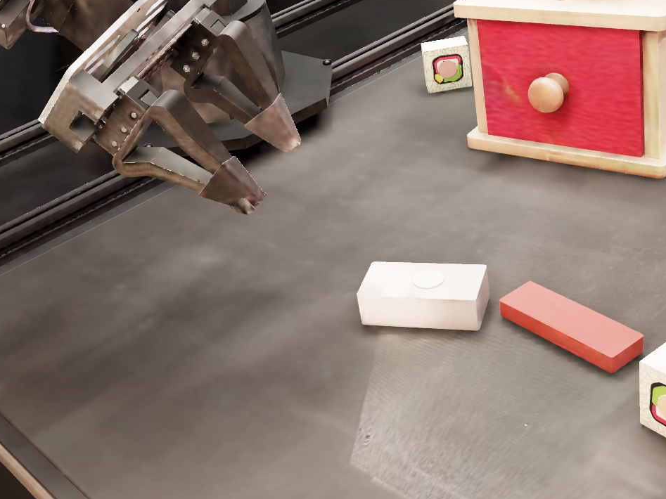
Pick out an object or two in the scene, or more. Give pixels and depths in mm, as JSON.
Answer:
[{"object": "white rectangular block", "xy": [443, 285], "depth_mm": 557}]

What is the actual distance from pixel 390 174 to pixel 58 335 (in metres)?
0.264

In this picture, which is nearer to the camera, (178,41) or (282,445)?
(282,445)

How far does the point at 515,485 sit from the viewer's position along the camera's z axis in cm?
45.1

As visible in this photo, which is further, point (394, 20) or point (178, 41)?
point (394, 20)

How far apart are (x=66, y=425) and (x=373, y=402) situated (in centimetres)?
16.9

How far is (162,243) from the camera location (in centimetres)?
69.7

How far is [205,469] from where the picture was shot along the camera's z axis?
0.492m

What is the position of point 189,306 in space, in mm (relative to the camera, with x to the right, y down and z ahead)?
(-90, 36, 621)

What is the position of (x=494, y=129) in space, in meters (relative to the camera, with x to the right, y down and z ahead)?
(0.117, -0.087, 0.726)

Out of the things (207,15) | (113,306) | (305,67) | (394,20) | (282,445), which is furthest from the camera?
(394,20)

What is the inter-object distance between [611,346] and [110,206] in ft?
1.337

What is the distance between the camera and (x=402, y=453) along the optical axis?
48.0 centimetres

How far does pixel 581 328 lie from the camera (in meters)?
0.520

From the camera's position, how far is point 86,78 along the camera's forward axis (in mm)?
492

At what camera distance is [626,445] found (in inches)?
18.15

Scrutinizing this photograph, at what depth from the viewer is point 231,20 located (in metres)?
0.771

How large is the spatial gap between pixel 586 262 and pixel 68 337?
317 millimetres
